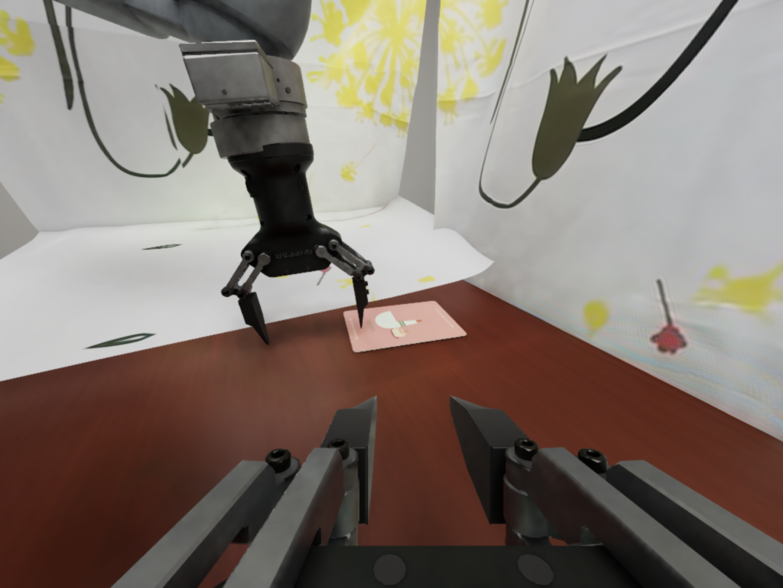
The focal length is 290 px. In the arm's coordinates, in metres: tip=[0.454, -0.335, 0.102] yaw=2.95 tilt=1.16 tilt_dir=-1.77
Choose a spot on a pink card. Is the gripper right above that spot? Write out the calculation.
Pink card: pixel (385, 334)
Where the gripper would land: (408, 507)
Error right in the image ≈ -0.015 m
Error up in the image ≈ 0.187 m
Image right, in the arm's axes = (cos(yaw), sin(yaw)) = (cos(2.95), sin(2.95)) = (-0.982, 0.190)
Image up, in the arm's axes = (-sin(yaw), cos(yaw)) = (-0.190, -0.982)
Move = error right * image right + error up * image up = -0.015 * (-0.982, 0.190) + 0.187 * (-0.190, -0.982) = (-0.021, -0.186) m
Goal = tip + move = (0.454, -0.335) + (-0.021, -0.186) = (0.433, -0.521) m
Length of the move = sqrt((-0.021)^2 + (-0.186)^2) = 0.187 m
Lined up (within 0.02 m)? 0.187 >= 0.02, so no
